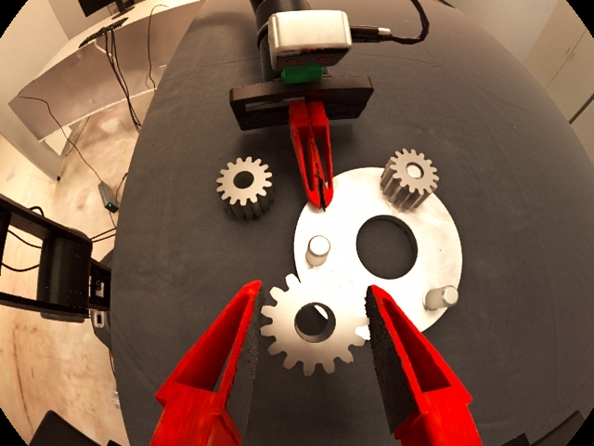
Q: distance between the point at 246,257 and the silver gear at 288,331? (in inches)
Answer: 3.9
The charger at 106,192 is how far from the camera? (in inches)
Answer: 45.6
Which one is closer up, the point at 423,297 or the silver gear at 288,331?
Answer: silver gear at 288,331
